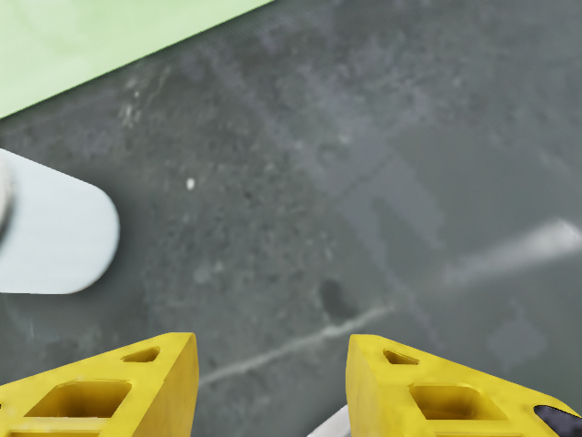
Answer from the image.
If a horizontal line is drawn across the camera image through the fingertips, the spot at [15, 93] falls above it.
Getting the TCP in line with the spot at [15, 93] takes 14cm to the left and 1cm up.
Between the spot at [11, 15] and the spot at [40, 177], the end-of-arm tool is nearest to the spot at [40, 177].
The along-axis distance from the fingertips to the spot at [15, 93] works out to 18cm.
